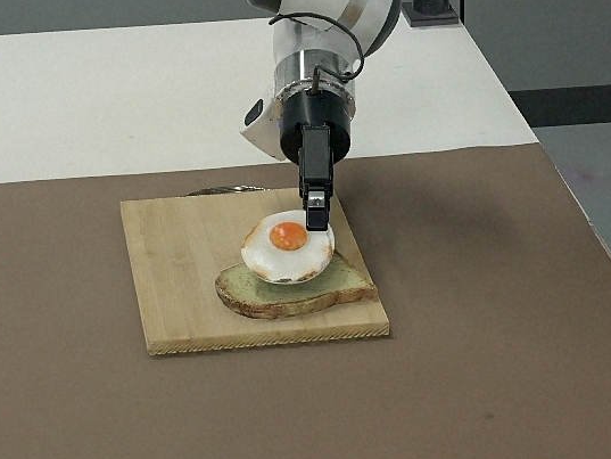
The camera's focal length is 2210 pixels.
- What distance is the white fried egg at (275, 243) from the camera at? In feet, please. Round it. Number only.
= 7
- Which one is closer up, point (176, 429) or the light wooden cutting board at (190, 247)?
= point (176, 429)
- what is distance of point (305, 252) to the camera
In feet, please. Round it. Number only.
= 7
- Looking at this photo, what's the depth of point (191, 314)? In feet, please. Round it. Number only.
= 7
